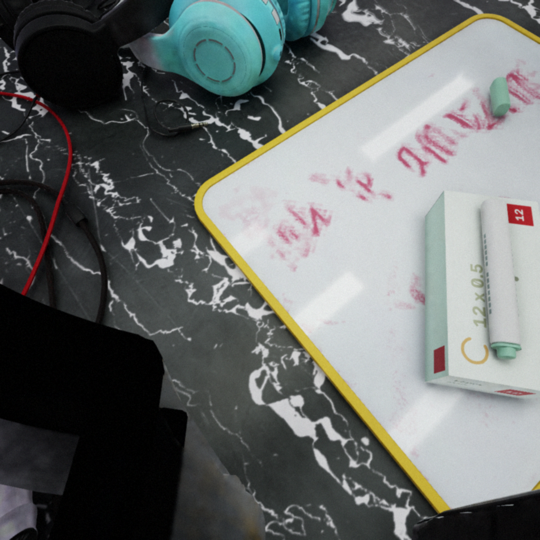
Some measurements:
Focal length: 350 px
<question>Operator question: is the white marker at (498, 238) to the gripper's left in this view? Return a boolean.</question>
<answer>false</answer>
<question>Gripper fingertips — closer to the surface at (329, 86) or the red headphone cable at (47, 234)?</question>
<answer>the red headphone cable at (47, 234)</answer>
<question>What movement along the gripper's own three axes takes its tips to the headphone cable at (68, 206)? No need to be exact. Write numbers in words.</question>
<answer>left by six inches, up by three inches, forward by eight inches</answer>
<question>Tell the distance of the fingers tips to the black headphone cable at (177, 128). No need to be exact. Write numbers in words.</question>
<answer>eleven inches</answer>
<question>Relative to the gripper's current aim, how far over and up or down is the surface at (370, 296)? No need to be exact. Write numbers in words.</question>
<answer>right by two inches, up by one inch</answer>
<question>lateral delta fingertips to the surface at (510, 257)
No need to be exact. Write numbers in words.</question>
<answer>right by five inches</answer>
